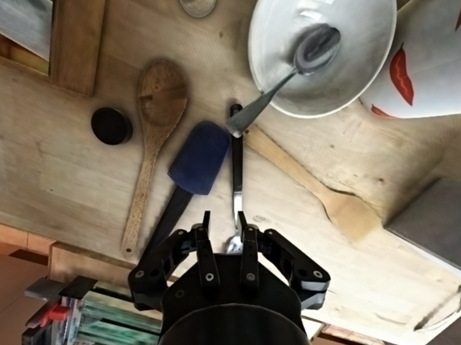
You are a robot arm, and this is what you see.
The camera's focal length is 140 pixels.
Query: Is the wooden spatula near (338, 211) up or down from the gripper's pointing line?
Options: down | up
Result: down
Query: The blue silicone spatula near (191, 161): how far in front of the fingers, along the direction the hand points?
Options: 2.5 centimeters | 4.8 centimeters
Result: 4.8 centimeters
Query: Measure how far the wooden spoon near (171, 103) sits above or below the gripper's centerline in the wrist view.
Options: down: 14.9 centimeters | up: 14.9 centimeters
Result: up: 14.9 centimeters
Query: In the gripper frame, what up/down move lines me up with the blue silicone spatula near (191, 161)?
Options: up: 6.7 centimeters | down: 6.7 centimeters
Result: up: 6.7 centimeters
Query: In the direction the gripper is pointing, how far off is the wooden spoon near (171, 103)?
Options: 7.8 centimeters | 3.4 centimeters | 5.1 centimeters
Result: 5.1 centimeters
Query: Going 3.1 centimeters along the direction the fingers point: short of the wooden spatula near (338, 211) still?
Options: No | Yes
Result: Yes
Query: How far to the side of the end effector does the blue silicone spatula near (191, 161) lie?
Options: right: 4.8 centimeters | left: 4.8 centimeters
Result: left: 4.8 centimeters
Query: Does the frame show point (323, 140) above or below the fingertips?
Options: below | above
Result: above
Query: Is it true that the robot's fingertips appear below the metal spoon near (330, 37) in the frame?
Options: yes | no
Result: yes
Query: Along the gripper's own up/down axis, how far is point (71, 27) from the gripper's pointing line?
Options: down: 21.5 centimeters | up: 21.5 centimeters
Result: up: 21.5 centimeters
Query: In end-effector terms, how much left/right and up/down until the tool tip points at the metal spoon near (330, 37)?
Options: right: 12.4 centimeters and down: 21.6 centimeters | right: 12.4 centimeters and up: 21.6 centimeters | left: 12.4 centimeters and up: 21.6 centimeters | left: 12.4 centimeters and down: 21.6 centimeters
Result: right: 12.4 centimeters and up: 21.6 centimeters
